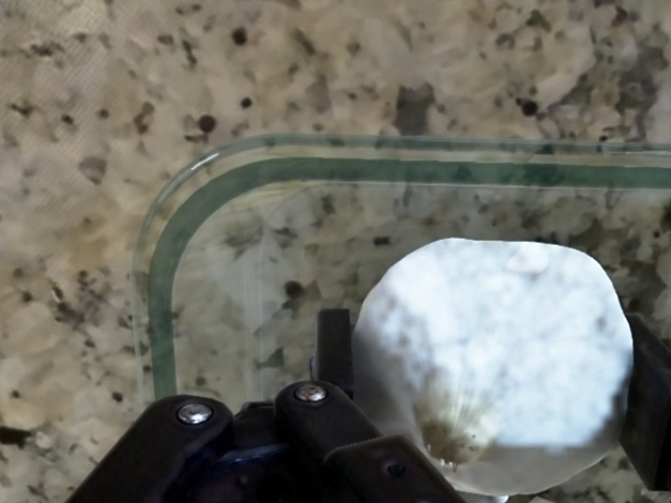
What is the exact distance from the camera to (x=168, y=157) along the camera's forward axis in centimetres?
19.0

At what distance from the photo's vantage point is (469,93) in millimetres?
185

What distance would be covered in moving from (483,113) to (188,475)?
121 mm

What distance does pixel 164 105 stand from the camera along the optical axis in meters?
0.186

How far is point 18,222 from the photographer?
7.66 inches

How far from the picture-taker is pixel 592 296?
0.456 feet

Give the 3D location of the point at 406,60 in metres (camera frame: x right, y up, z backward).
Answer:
(0.017, 0.045, -0.182)

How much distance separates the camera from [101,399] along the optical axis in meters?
0.210

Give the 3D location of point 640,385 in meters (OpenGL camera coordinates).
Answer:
(0.060, -0.026, -0.141)

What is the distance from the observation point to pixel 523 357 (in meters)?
0.132

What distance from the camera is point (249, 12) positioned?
0.588ft

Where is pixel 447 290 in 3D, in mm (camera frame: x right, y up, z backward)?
(21, -8, -139)

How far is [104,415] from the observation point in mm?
212
